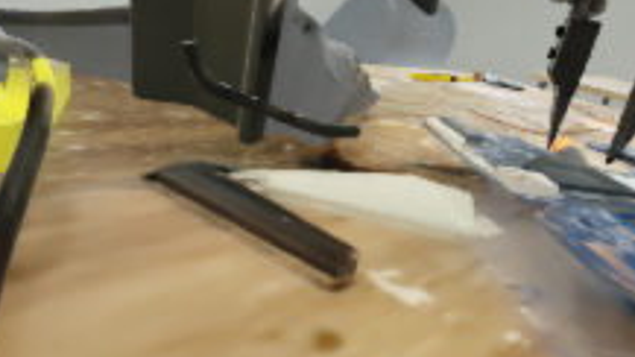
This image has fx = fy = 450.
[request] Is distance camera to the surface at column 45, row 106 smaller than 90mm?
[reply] nope
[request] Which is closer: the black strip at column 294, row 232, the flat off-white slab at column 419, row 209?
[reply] the black strip
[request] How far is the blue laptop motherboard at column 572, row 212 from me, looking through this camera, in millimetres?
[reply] approx. 129mm
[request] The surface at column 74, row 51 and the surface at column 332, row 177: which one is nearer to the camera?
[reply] the surface at column 332, row 177
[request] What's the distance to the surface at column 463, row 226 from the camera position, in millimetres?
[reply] approx. 143mm
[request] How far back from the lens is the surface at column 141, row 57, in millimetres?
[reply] approx. 207mm
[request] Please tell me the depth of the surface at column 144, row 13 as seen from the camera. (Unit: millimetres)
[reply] approx. 200mm
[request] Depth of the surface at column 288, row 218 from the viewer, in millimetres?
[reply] approx. 123mm
